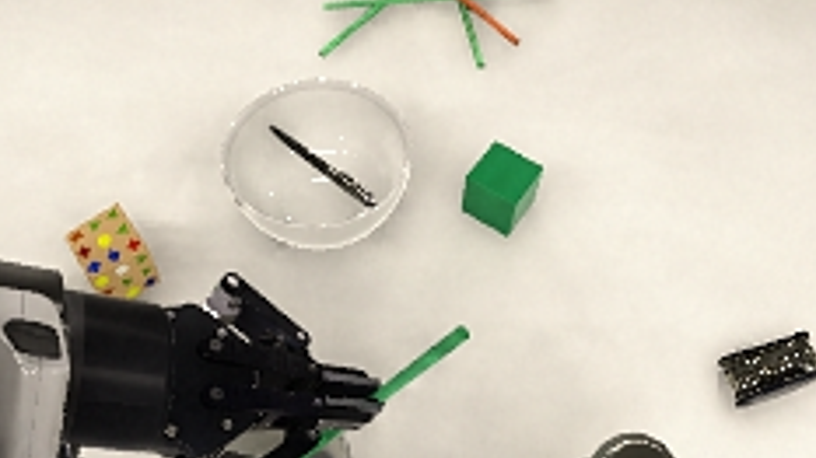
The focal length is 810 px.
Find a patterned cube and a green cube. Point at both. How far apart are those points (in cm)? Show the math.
Patterned cube: at (103, 260), depth ~ 60.6 cm
Green cube: at (502, 176), depth ~ 66.1 cm
Gap in the image plane ~ 32.6 cm
Depth gap = 66.1 - 60.6 = 5.5 cm
Total distance = sqrt(gap in the image plane**2 + depth gap**2) = sqrt(32.6**2 + 5.5**2) = 33.1 cm
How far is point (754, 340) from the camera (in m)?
0.636
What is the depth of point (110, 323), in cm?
34.4
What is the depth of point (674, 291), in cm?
66.1
